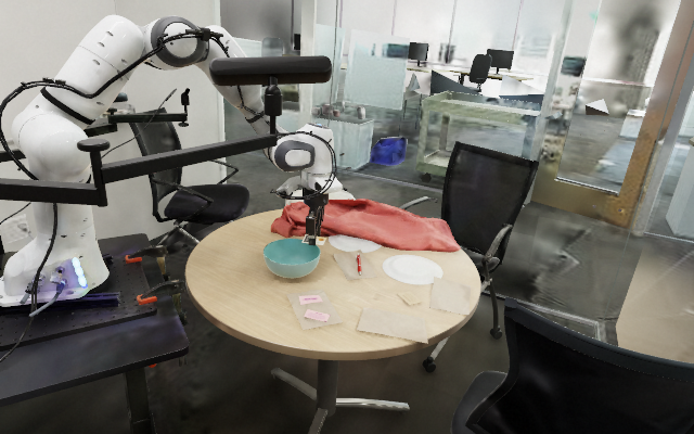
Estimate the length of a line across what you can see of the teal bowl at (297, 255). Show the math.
Physical size ≈ 15.9 cm
Opposite edges: (264, 258), (319, 258)
Apparent size = 319 - 264 = 55 px
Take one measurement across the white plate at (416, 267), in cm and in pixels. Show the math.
Physical size ≈ 19.0 cm
Opposite edges: (382, 266), (443, 273)
Apparent size = √((443 - 382)² + (273 - 266)²) = 61 px
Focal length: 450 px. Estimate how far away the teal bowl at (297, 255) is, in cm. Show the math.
Distance = focal length · physical size / apparent size = 450 · 15.9 / 55 = 130.1 cm
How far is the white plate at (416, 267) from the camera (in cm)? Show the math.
Distance = focal length · physical size / apparent size = 450 · 19.0 / 61 = 140.2 cm
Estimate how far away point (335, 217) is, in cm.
165.5
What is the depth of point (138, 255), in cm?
122.5
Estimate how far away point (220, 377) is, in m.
1.94
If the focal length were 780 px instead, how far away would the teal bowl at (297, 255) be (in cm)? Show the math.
Distance = focal length · physical size / apparent size = 780 · 15.9 / 55 = 225.5 cm
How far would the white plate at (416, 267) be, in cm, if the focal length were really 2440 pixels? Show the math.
Distance = focal length · physical size / apparent size = 2440 · 19.0 / 61 = 760.0 cm
